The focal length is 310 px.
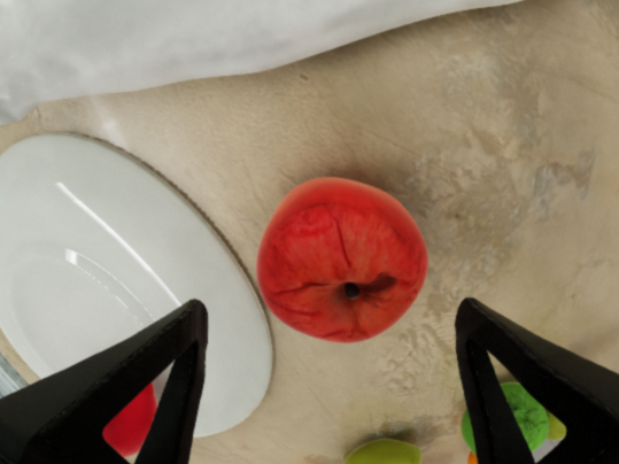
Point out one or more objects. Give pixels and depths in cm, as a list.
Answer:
- red apple (342,271): 8.6 cm

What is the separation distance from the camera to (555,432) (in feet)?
0.519

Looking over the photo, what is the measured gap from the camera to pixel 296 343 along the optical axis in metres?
0.170

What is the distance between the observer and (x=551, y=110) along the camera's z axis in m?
0.118

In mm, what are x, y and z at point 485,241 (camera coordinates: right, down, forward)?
(94, 5, 147)

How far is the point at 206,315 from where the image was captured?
9.9cm

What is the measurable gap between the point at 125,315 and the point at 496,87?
0.218 meters

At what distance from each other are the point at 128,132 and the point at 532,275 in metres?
0.238

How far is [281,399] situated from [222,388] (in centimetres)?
4.6

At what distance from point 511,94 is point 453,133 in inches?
1.55

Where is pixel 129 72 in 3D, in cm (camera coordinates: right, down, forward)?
(-5.2, -4.5, 7.0)

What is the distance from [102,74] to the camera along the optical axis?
67 mm

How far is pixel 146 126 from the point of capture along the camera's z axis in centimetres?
12.0

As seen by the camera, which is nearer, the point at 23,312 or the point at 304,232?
the point at 304,232

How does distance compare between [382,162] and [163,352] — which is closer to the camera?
[163,352]

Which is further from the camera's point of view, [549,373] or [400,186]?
[400,186]

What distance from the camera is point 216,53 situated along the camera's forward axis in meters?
0.078

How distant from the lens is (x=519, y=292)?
163 mm
